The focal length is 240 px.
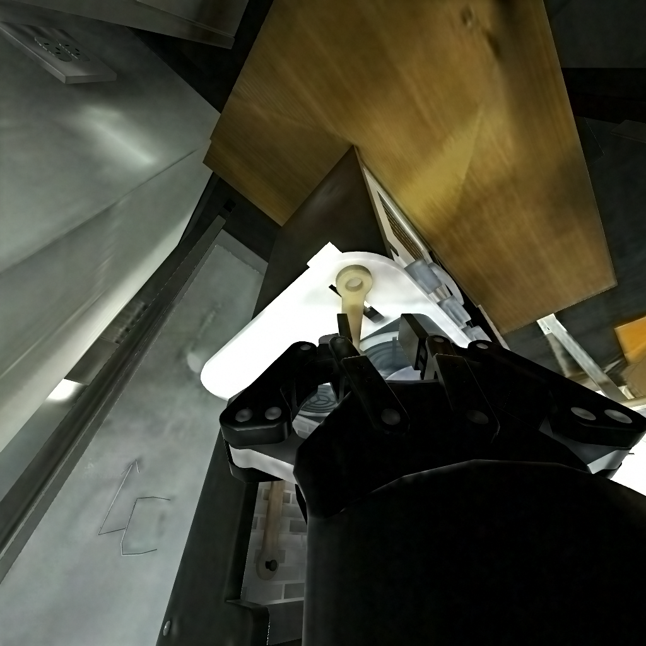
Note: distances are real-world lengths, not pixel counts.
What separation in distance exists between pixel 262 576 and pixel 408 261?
40.6 cm

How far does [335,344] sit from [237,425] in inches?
2.34

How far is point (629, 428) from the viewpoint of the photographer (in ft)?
0.239

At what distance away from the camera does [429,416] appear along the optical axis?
3.20 inches

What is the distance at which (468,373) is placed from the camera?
0.092 metres

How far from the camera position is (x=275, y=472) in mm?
78

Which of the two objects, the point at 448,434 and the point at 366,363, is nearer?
the point at 448,434

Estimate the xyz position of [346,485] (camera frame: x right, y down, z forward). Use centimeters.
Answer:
(0.6, 4.1, 6.1)

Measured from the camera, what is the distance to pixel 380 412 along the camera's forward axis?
0.244 feet

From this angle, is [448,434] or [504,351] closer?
[448,434]

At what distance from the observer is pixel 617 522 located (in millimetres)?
31

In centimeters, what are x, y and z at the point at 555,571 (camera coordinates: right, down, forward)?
(2.6, 2.7, 2.7)

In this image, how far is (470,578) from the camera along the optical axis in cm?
2.8

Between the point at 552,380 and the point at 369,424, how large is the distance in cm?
7.6

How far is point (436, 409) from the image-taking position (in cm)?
8.4

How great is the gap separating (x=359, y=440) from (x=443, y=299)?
264 mm

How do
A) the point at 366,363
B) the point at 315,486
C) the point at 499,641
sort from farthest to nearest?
the point at 366,363
the point at 315,486
the point at 499,641
